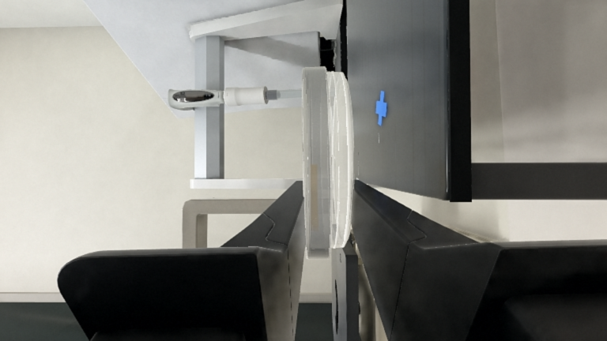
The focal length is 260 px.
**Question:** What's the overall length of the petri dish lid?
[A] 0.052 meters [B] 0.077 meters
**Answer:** B

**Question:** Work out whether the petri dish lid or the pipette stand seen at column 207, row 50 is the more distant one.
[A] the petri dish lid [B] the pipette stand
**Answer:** B

